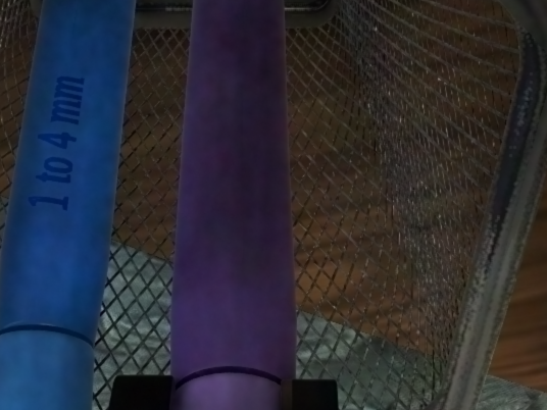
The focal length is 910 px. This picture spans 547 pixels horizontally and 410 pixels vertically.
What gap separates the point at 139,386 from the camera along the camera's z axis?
10.7cm

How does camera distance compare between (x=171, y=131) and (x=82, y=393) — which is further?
(x=171, y=131)

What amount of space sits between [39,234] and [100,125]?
0.024m

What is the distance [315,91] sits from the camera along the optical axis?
228mm

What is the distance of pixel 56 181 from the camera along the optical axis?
0.149 m

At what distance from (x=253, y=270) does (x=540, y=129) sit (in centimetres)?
4.2

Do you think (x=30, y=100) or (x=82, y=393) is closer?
(x=82, y=393)

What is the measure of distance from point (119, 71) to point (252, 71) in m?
0.033

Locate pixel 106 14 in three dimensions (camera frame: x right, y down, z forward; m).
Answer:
(-0.031, -0.035, 0.169)

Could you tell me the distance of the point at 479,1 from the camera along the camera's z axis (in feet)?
0.685

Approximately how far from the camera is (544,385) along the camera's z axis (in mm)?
326

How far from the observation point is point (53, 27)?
0.166 meters

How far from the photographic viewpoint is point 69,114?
6.12 inches

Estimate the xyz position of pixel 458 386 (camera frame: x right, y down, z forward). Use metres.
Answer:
(0.026, 0.026, 0.128)

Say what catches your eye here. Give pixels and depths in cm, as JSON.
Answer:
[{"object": "mesh bin", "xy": [540, 61], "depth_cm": 8.7}, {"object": "purple marker", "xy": [243, 213], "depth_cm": 12.4}]

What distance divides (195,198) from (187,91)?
28 mm

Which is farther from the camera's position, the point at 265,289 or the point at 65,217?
the point at 65,217

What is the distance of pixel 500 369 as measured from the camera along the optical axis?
319 millimetres
